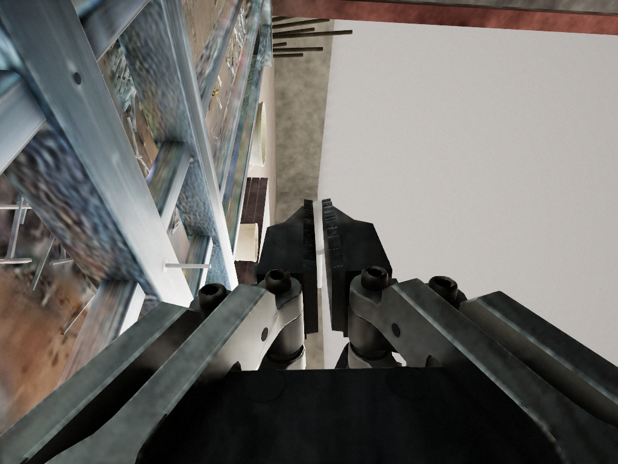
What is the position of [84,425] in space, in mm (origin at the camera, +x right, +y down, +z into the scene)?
(-26, 23, 41)

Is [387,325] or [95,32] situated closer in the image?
[387,325]

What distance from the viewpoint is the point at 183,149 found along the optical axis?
294 millimetres

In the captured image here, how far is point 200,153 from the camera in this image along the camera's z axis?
0.313 metres

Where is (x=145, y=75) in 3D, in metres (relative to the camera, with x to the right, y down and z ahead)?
(-0.121, -0.116, 0.256)

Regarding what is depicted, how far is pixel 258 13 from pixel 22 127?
0.899 metres

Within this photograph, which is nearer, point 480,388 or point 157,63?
point 480,388

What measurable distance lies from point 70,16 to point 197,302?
13.1 cm

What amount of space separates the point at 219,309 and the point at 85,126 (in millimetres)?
127

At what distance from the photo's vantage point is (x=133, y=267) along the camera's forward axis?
0.650ft

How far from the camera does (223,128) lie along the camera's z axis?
0.535m

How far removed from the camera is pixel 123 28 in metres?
0.180

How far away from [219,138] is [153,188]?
0.917 ft

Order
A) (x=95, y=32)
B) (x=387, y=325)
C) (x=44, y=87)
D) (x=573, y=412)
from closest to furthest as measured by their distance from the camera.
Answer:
(x=573, y=412) < (x=387, y=325) < (x=44, y=87) < (x=95, y=32)

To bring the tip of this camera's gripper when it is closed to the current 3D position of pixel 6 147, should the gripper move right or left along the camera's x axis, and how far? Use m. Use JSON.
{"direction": "left", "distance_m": 0.098}

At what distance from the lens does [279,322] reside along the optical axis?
0.067 meters

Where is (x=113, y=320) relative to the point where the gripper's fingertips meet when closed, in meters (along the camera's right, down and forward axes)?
(-0.111, 0.057, 0.052)

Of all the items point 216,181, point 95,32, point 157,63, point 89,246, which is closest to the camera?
point 95,32

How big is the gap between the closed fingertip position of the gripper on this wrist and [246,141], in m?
0.630

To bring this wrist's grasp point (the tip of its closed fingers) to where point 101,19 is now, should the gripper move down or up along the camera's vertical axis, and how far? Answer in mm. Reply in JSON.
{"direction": "up", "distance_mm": 89}

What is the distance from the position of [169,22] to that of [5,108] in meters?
0.160

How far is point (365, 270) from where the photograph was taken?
0.072 meters

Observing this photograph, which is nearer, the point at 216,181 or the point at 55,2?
the point at 55,2

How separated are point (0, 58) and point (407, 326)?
0.143m

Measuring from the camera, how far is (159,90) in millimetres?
265

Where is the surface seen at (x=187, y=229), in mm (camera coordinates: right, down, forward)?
(-136, -2, 390)

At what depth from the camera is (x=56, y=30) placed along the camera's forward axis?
0.122 metres
